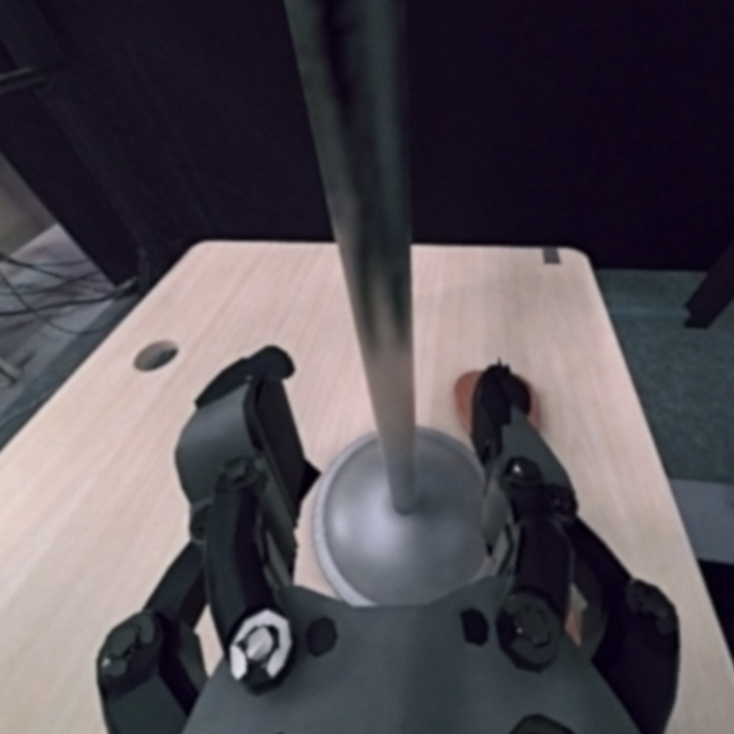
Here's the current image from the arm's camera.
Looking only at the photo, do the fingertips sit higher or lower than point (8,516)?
higher
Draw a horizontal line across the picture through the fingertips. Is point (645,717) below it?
yes
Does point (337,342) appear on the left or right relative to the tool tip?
left
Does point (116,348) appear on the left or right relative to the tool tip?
left
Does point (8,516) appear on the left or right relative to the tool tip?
left
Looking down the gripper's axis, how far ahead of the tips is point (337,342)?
22.8 centimeters
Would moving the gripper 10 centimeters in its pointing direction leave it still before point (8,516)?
no
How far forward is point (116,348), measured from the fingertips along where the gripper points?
25.4 centimeters
